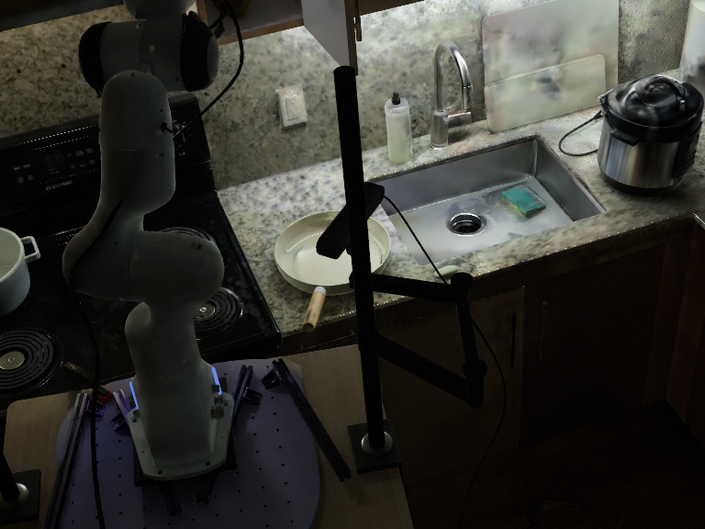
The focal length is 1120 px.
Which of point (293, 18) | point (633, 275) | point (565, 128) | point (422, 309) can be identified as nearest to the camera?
point (293, 18)

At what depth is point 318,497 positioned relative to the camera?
1854mm

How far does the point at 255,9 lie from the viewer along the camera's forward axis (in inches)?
100.02

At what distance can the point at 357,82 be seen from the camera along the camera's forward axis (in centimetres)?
298.8

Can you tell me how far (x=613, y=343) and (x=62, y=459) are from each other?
1694 mm

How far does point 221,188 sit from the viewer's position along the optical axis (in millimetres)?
3048

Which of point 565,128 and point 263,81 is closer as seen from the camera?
point 263,81

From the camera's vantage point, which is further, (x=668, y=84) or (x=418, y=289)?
(x=668, y=84)

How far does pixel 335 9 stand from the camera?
227.2cm

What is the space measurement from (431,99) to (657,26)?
2.317 feet

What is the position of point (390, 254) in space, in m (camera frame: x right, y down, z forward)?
(0.095, -0.024, 2.791)

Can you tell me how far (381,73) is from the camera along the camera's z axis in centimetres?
299.6

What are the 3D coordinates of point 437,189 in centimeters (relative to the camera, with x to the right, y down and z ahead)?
(23.8, -20.9, 313.4)

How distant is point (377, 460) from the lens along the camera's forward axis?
1890 millimetres

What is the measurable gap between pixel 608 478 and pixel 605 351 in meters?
0.419

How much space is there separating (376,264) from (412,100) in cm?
56.6

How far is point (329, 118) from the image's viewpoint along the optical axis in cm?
302.7
